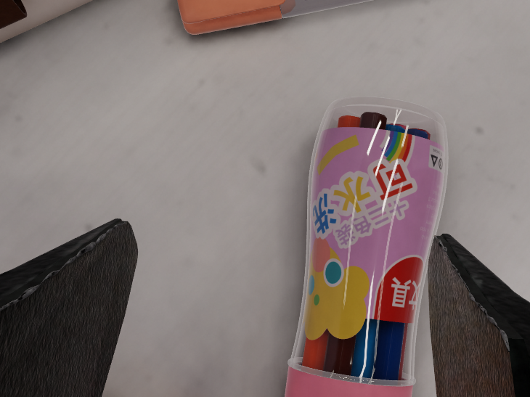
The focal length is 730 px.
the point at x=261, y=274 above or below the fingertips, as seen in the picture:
Below.
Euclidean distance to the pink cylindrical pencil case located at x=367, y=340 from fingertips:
10.7 cm.
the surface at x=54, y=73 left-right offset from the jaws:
Left by 11.0 cm.
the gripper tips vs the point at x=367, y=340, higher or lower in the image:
Higher.
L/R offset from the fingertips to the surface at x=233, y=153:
Left by 3.5 cm.
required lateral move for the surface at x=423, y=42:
Right.
